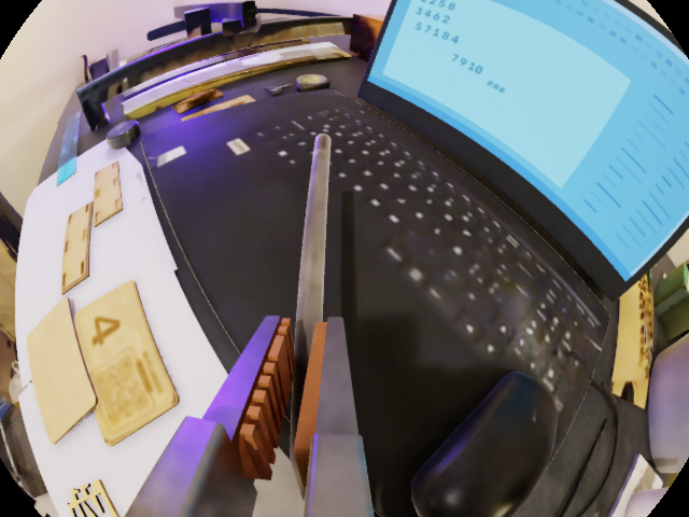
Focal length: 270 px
So is pixel (233, 226) further from the camera than 10 centimetres, would you say? Reply YES or NO. -> YES.
So is the tan wooden side strip at pixel (71, 262) further from the camera than 30 centimetres, would you say? Reply YES or NO. -> NO.
So is pixel (227, 331) further from the camera than 7 centimetres, would you say? Reply YES or NO. -> YES.
